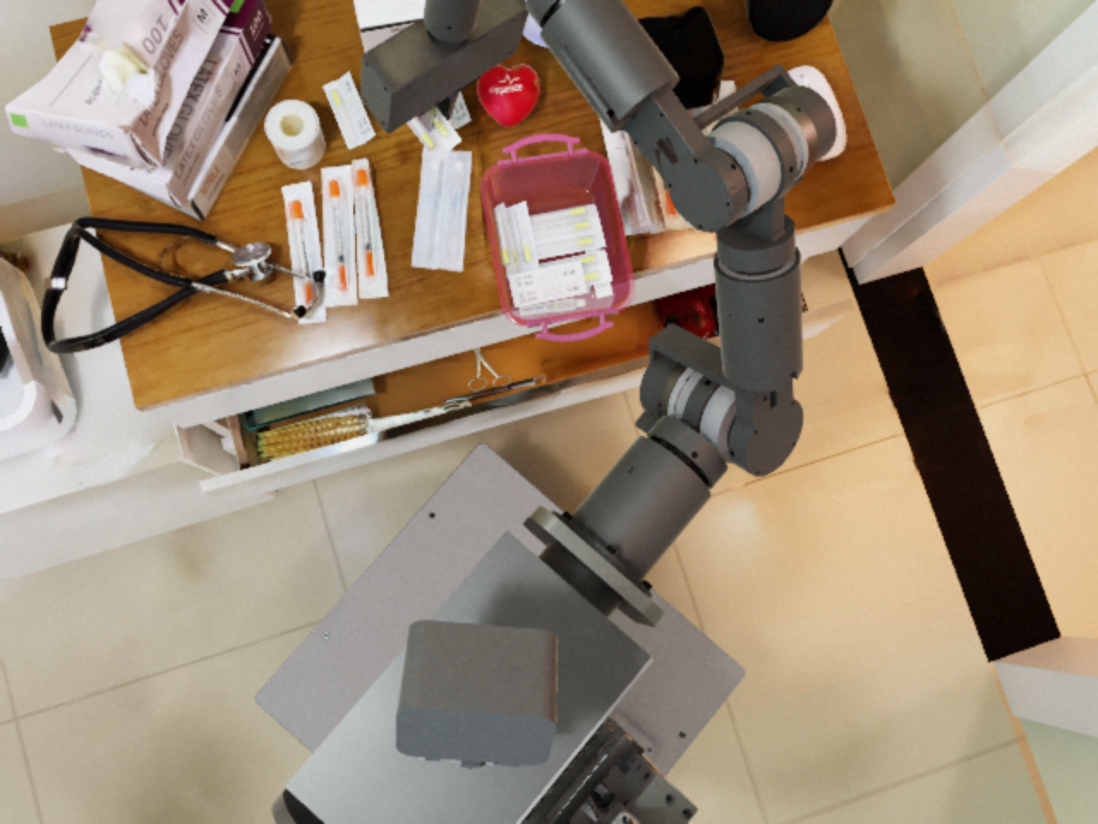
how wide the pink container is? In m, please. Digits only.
0.144
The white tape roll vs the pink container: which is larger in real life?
pink container
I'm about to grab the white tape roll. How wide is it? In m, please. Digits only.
0.055
